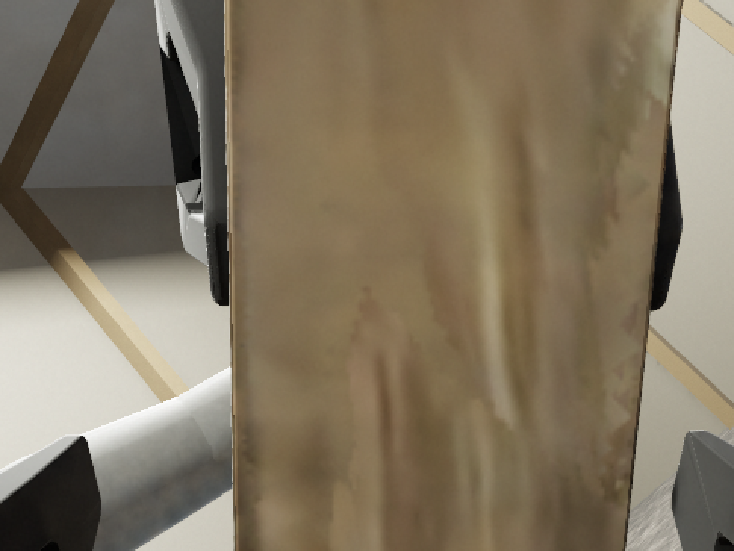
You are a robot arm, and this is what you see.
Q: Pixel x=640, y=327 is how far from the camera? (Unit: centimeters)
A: 10.7 cm.
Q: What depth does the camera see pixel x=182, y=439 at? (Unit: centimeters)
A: 46.9 cm.
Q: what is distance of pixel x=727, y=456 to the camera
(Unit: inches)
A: 3.9 in.
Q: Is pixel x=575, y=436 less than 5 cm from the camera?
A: No.
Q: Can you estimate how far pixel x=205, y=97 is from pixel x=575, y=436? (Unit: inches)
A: 2.9 in.
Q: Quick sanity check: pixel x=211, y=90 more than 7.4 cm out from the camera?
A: Yes.
